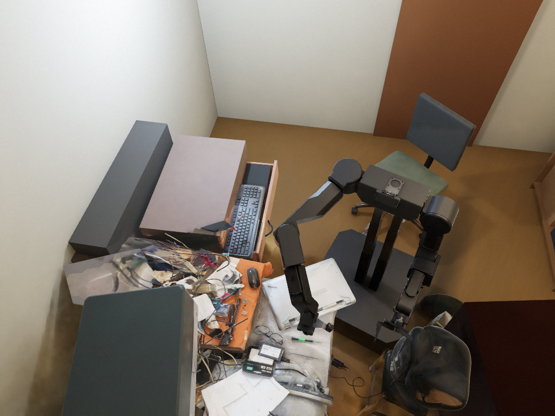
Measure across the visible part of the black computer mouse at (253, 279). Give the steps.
Physical size ≈ 9.9 cm
Edge pixels: (251, 267), (255, 288)
Size in the image = √((255 - 251)² + (288 - 267)²) = 21 px
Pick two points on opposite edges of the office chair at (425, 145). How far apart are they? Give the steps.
Physical size ≈ 39.4 cm
Edge pixels: (407, 134), (457, 166)
Size in the image = √((457 - 407)² + (166 - 134)²) = 59 px
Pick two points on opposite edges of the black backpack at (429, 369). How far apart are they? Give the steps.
Physical size ≈ 34.4 cm
Edge pixels: (427, 408), (433, 326)
Size in the image = √((433 - 427)² + (408 - 326)²) = 82 px
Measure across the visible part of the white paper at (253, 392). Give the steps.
Physical size ≈ 34.0 cm
Edge pixels: (201, 392), (289, 392)
Size in the image = 289 - 201 = 88 px
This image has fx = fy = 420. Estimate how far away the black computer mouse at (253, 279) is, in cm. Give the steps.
Depth = focal length · physical size / size in the image = 420 · 9.9 / 21 = 198.0 cm
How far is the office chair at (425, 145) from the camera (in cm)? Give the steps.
Depth = focal length · physical size / size in the image = 420 · 39.4 / 59 = 280.5 cm
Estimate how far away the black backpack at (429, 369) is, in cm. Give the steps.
Depth = focal length · physical size / size in the image = 420 · 34.4 / 82 = 176.2 cm
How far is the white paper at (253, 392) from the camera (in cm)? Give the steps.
Depth = focal length · physical size / size in the image = 420 · 34.0 / 88 = 162.3 cm
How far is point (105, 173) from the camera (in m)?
2.107
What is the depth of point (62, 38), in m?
1.660
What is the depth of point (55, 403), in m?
1.946
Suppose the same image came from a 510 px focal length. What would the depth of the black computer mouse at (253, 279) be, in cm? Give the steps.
Depth = focal length · physical size / size in the image = 510 · 9.9 / 21 = 240.4 cm
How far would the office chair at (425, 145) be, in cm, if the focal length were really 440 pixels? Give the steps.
Depth = focal length · physical size / size in the image = 440 · 39.4 / 59 = 293.8 cm
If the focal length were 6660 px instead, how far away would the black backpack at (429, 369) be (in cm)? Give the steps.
Depth = focal length · physical size / size in the image = 6660 · 34.4 / 82 = 2794.0 cm
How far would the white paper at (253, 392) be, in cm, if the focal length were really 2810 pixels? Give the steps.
Depth = focal length · physical size / size in the image = 2810 · 34.0 / 88 = 1085.7 cm
